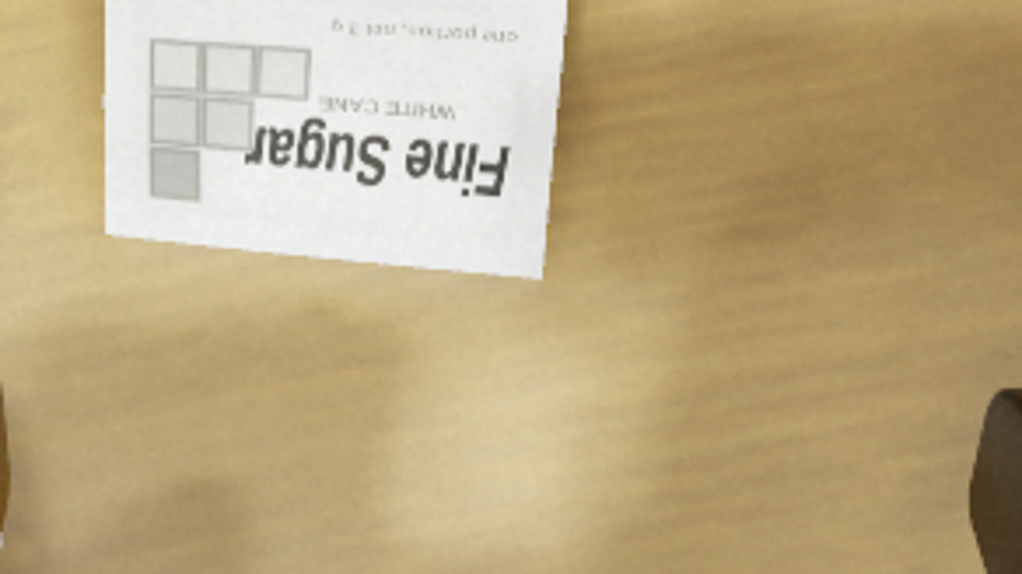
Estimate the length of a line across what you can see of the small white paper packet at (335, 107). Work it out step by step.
Physical span ~ 5.6 cm
Opposite edges: (105, 86), (555, 127)
Span in the image = sqrt((555 - 105)**2 + (127 - 86)**2) = 452 px
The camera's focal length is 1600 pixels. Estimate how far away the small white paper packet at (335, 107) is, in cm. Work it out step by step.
Distance = focal length * physical span / span in the image = 1600 * 5.6 / 452 = 19.8 cm
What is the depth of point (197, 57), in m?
0.197
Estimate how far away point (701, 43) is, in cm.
20.8
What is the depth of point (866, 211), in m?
0.206
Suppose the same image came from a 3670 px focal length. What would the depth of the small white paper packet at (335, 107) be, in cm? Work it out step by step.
Distance = focal length * physical span / span in the image = 3670 * 5.6 / 452 = 45.5 cm
